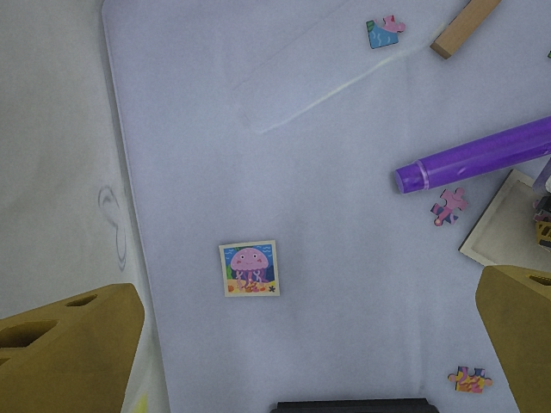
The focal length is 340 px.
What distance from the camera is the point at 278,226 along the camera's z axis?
0.404m

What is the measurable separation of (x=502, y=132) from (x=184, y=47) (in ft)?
1.186

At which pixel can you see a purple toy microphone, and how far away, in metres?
(473, 157), 0.344 metres

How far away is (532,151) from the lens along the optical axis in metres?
0.338

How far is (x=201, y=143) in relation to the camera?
0.403 metres

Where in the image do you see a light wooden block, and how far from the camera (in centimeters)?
(450, 44), 35.7 centimeters

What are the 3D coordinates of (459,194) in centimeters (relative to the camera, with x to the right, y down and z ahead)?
(20.8, -1.4, 38.2)

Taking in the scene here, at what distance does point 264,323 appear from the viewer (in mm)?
416

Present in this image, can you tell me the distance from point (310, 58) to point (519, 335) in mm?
367

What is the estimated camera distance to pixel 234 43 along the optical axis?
39.0 centimetres

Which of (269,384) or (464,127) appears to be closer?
(464,127)

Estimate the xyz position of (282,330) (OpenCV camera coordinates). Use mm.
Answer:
(9, 153, 415)

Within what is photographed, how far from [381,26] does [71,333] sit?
41.4cm

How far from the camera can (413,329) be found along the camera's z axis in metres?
0.402

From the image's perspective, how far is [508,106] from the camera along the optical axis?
0.373 metres

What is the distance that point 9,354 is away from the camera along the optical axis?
0.203ft

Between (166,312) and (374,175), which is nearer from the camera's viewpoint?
(374,175)

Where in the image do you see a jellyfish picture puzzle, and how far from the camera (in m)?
[256,265], 0.408 m

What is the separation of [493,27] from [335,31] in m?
0.171
